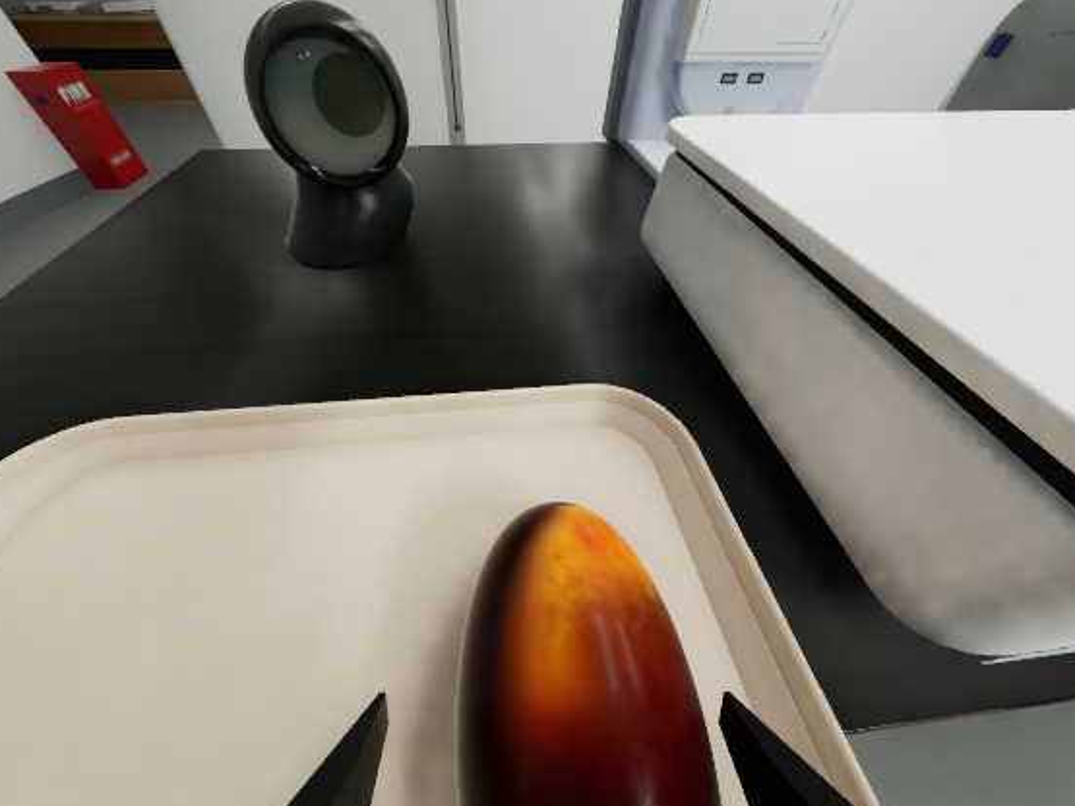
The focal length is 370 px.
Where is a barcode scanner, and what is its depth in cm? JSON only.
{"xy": [347, 173], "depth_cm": 27.2}
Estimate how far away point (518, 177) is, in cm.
45.7
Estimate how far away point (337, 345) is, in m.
0.253
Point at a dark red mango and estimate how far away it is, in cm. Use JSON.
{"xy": [630, 779], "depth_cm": 7.4}
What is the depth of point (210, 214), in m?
0.382
